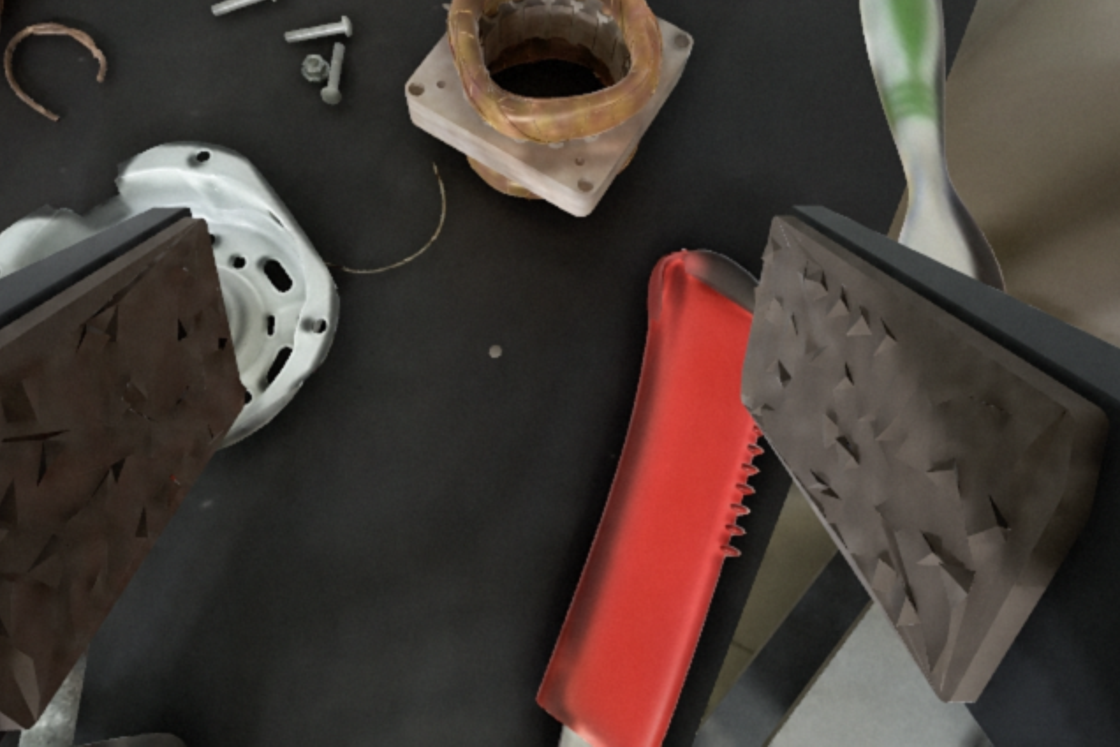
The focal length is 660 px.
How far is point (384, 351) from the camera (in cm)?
20.4
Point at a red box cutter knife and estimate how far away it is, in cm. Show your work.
Position in the image: (613, 610)
Endpoints: (609, 491), (741, 527)
Size in the image = sqrt((741 - 609)^2 + (527 - 491)^2) = 137 px
Actual size ≈ 3.7 cm
Distance from the camera = focal length * actual size / size in the image = 660 * 3.7 / 137 = 17.8 cm
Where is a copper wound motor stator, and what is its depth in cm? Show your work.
Position in the image: (569, 138)
Endpoints: (447, 15), (643, 133)
Size in the image = sqrt((643 - 447)^2 + (133 - 15)^2) = 229 px
Actual size ≈ 6.5 cm
Distance from the camera = focal length * actual size / size in the image = 660 * 6.5 / 229 = 18.7 cm
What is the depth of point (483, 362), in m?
0.20
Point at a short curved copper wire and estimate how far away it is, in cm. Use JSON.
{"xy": [9, 50], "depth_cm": 22.6}
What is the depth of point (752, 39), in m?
0.24
